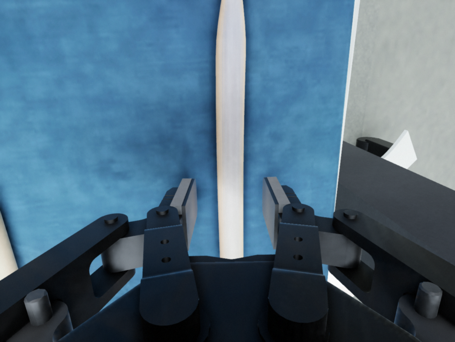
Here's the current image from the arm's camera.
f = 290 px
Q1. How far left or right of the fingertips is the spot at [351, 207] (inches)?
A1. right: 7.2 inches

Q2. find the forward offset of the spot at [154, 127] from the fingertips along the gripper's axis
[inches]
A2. 0.4 inches

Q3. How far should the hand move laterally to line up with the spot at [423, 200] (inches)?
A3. right: 10.4 inches

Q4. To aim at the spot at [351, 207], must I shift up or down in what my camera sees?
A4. down

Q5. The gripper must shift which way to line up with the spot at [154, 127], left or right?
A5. left

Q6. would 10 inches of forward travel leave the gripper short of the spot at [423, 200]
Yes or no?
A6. no

